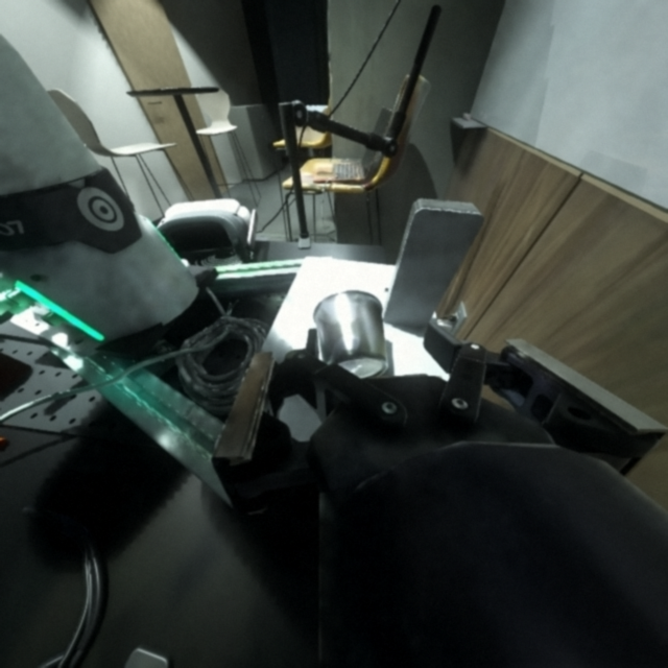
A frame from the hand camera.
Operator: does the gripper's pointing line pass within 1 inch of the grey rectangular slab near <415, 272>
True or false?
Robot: false
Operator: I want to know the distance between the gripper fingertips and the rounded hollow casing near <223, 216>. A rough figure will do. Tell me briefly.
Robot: 16 inches in a straight line.
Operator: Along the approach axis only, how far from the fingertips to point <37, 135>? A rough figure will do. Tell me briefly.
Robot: Estimated 2 inches.
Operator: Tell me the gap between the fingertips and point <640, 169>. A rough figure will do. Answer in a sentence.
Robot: I'd put it at 16 inches.
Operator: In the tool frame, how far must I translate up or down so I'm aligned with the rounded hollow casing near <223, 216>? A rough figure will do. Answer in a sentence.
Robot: Move the gripper 4 inches up.
